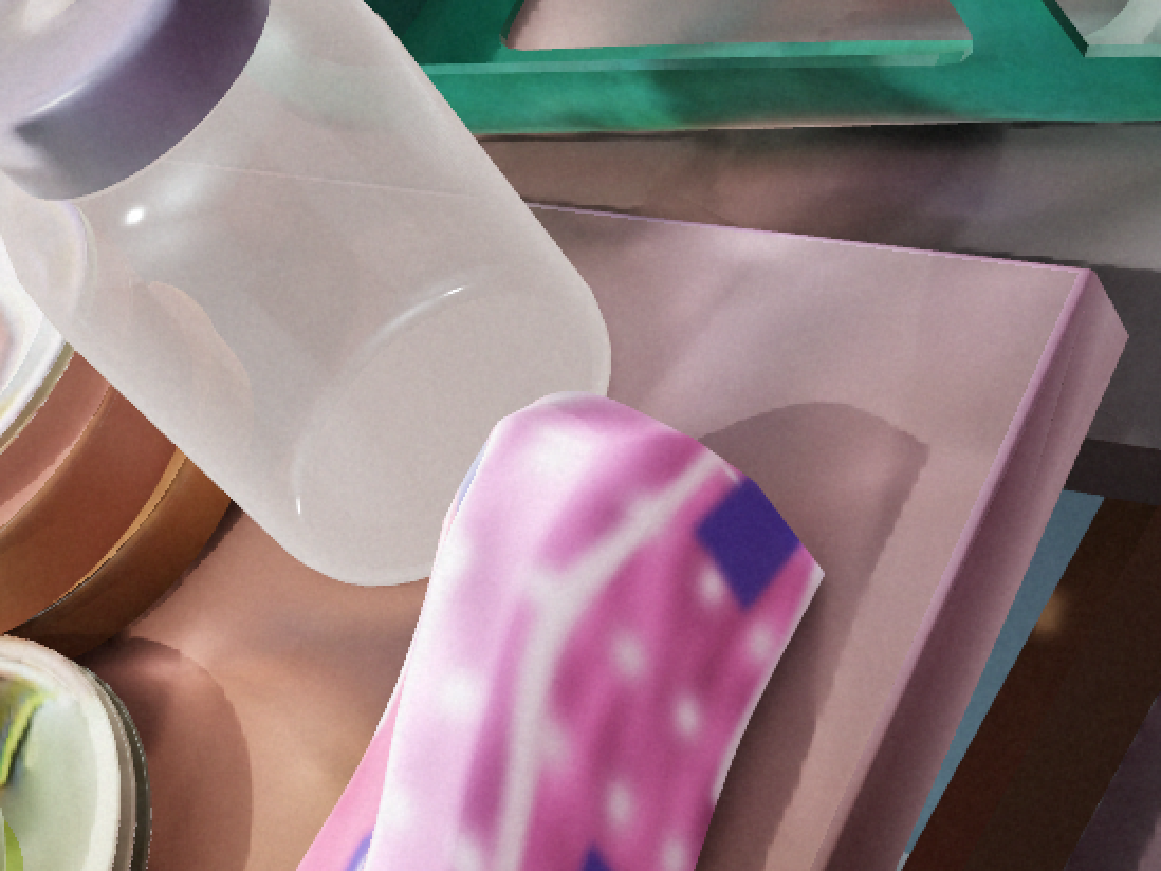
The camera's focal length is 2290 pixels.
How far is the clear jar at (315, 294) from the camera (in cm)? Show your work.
Physical span ≈ 12.4 cm
Edge pixels: (150, 422), (490, 160)
Span in pixels = √((490 − 150)² + (422 − 160)²) = 429 px
Depth = focal length × physical span ÷ span in pixels = 2290 × 12.4 ÷ 429 = 66.2 cm
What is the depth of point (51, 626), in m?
0.764
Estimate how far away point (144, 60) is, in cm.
58.4
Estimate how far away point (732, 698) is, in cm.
60.5
